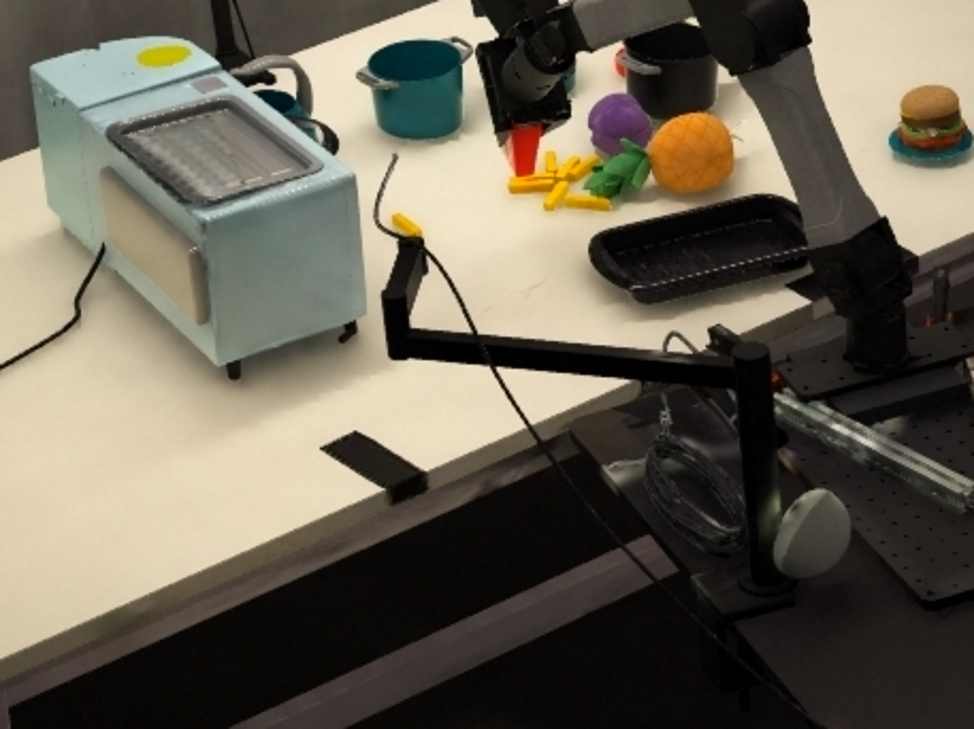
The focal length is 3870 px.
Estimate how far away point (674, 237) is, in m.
4.324
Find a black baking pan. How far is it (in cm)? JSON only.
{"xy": [655, 273], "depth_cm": 426.0}
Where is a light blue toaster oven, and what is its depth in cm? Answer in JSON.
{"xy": [235, 258], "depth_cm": 405.0}
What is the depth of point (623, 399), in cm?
407.2
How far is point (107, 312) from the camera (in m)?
4.274
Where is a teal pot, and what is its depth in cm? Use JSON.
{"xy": [433, 73], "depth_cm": 465.3}
